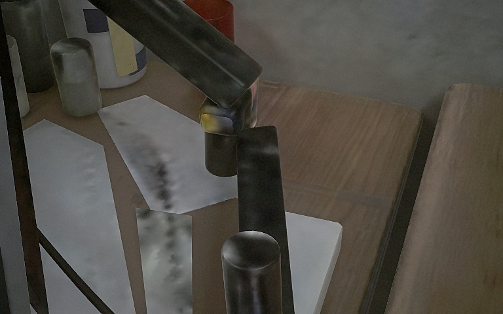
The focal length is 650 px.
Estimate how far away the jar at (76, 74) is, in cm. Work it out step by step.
True size ≈ 10.8 cm
Endpoints: (68, 38), (86, 116)
Apparent size = √((86 − 68)² + (116 − 38)²) = 80 px
Depth = focal length × true size / apparent size = 650 × 10.8 / 80 = 87.8 cm
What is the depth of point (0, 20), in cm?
43.4
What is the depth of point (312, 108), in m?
0.910
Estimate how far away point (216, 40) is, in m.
0.616
